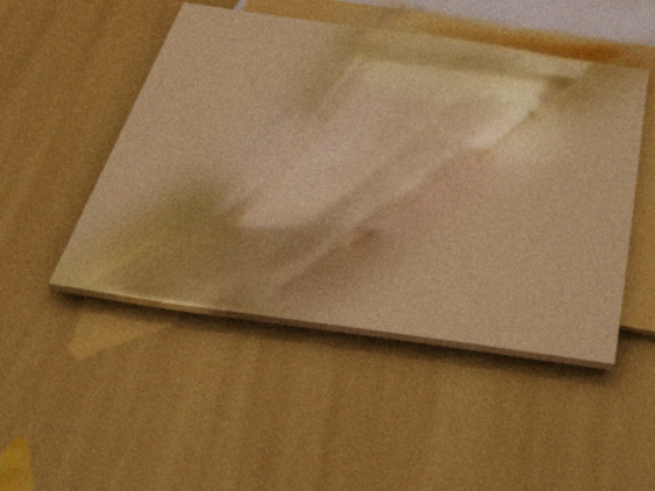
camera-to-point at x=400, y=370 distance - 31.1 centimeters
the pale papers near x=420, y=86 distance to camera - 36.5 centimeters
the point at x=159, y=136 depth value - 35.4 centimeters
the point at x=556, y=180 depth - 34.0 centimeters
